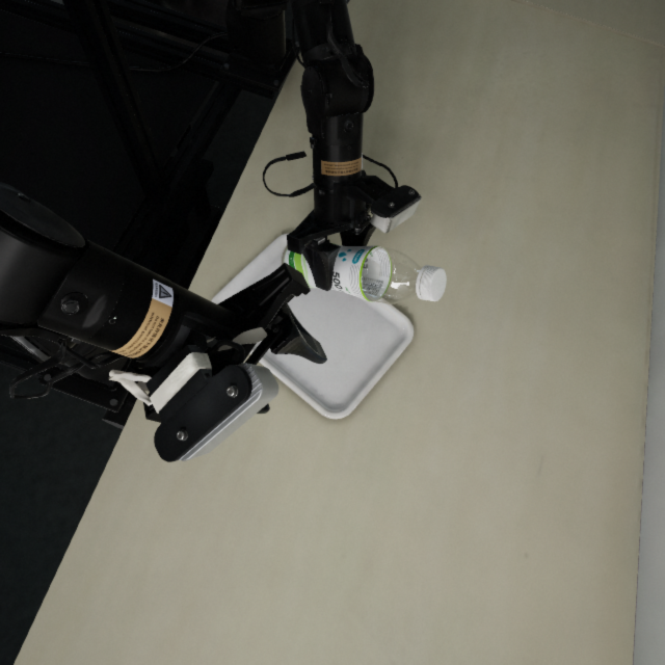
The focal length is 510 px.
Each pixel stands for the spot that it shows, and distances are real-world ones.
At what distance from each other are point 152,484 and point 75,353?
363 mm

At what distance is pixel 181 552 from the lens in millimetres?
623

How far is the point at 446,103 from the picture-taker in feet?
3.08

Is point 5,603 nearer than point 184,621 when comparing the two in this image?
No

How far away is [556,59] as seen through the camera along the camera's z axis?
100.4cm

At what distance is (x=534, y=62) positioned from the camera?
1.00 meters

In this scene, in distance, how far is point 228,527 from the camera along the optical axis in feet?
2.09

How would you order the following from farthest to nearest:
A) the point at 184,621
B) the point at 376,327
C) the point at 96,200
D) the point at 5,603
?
the point at 5,603 > the point at 96,200 > the point at 376,327 > the point at 184,621

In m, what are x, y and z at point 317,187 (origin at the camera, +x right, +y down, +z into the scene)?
(-0.017, -0.167, 0.583)

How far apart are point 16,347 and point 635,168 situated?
1052 mm

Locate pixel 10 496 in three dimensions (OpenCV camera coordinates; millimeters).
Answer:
(-835, 425, 1312)

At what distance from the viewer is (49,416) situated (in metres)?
1.40

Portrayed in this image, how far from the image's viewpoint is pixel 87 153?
84.1 centimetres

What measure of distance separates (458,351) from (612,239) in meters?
0.35

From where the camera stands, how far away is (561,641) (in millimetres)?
619

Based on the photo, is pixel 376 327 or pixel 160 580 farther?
pixel 376 327

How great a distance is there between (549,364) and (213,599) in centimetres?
56.1

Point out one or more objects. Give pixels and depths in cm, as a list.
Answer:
- white bottle cap [432, 293]: 57.2 cm
- clear bottle [358, 276]: 60.5 cm
